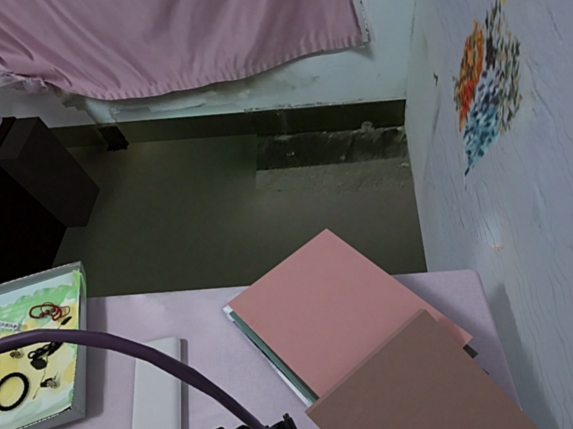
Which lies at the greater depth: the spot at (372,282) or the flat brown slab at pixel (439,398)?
the spot at (372,282)
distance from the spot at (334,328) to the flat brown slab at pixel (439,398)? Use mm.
approximately 149 millimeters
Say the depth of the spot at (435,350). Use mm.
approximately 516 millimeters
